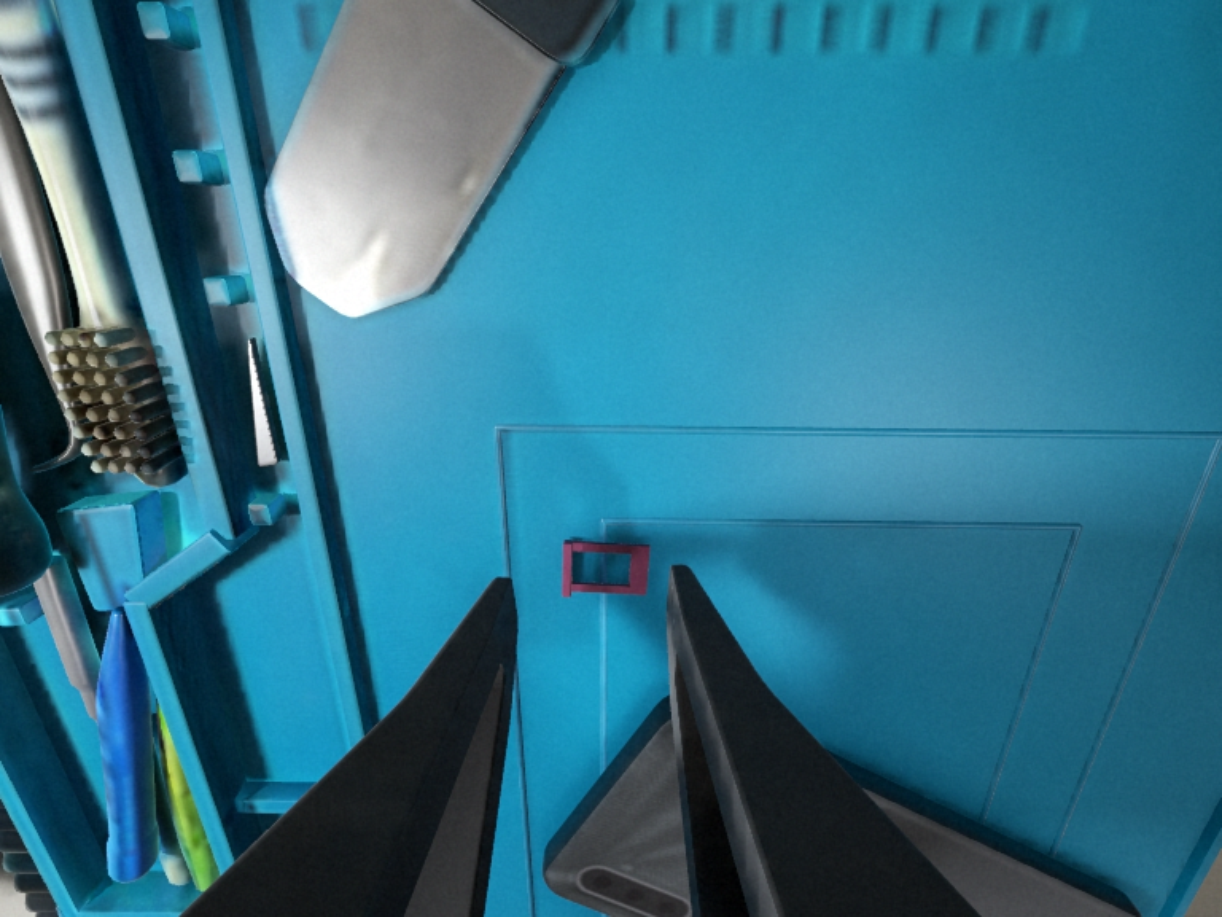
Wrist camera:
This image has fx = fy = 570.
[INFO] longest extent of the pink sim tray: 1.8 centimetres
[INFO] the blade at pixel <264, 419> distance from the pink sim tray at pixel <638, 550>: 8.0 centimetres
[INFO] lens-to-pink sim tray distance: 12.3 centimetres
